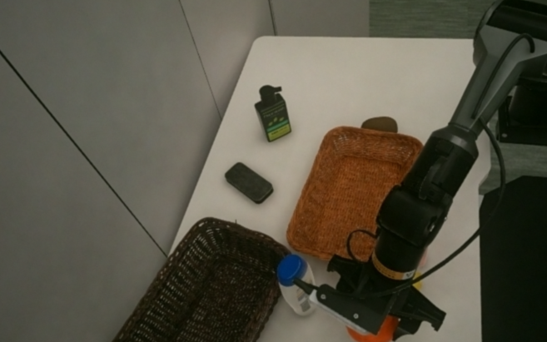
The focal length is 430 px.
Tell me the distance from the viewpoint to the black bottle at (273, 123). 94.8 cm
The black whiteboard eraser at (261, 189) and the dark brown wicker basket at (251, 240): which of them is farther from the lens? the black whiteboard eraser
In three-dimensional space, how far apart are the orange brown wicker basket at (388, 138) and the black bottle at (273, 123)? 25.0 cm
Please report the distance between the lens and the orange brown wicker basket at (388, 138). 85.8 cm
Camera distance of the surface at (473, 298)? 70.9 cm
